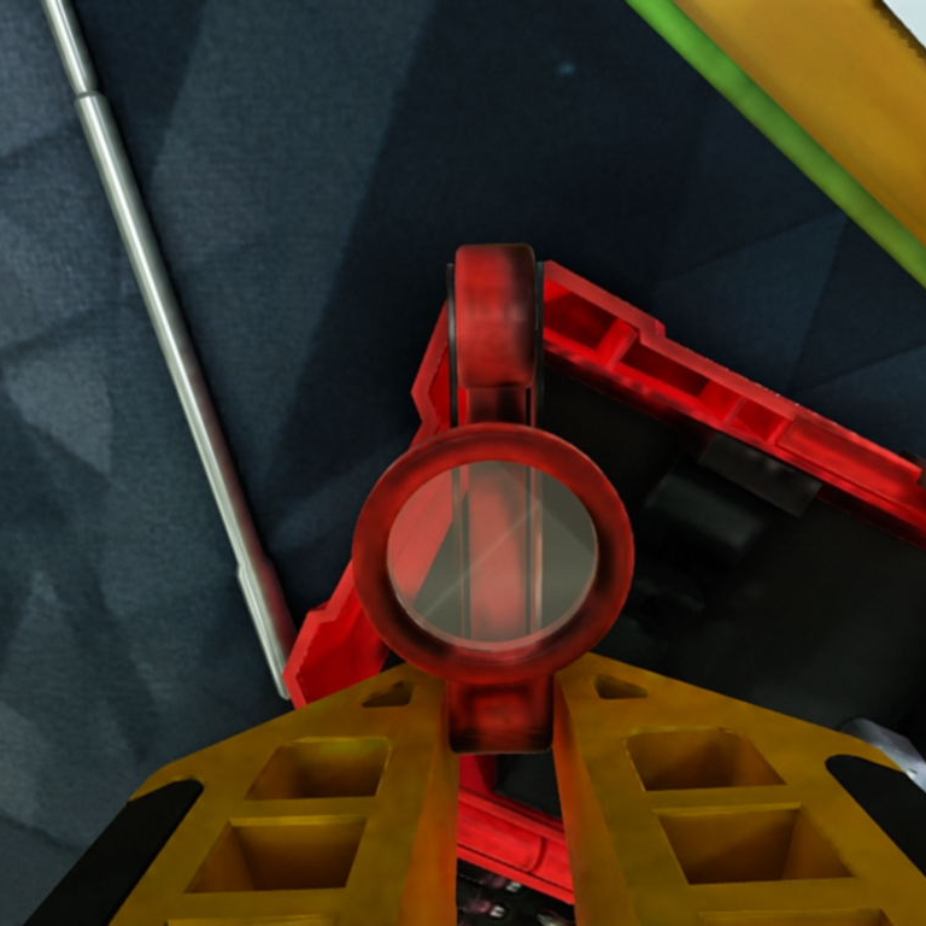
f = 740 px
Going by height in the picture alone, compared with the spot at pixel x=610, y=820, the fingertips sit higher.
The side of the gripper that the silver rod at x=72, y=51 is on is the left.
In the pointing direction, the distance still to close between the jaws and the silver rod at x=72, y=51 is 0.058 metres.
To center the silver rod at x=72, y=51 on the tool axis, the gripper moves 0.063 metres to the left and 0.070 metres up.
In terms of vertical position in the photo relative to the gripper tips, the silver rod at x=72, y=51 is further up.
